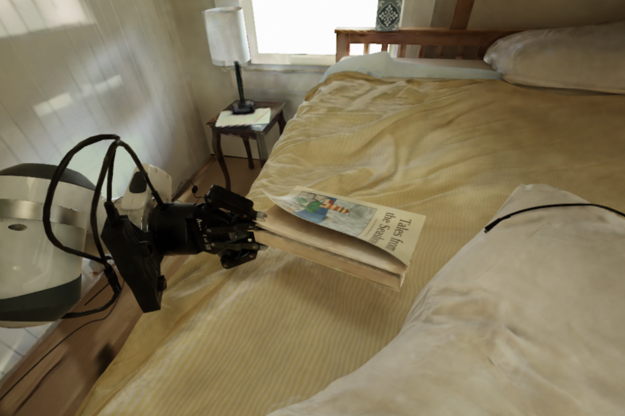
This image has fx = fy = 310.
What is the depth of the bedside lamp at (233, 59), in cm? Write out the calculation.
Actual size ≈ 20.8 cm
Opposite edges: (212, 63), (249, 57)
Apparent size = √((249 − 212)² + (63 − 57)²) = 37 px
Distance from the camera = focal length × actual size / apparent size = 310 × 20.8 / 37 = 174.3 cm
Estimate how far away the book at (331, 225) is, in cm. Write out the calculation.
Actual size ≈ 19.9 cm
Opposite edges: (273, 205), (412, 253)
Apparent size = √((412 − 273)² + (253 − 205)²) = 147 px
Distance from the camera = focal length × actual size / apparent size = 310 × 19.9 / 147 = 42.0 cm
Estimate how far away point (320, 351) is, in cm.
48.9
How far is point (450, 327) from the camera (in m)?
0.34
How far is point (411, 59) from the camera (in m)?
1.56
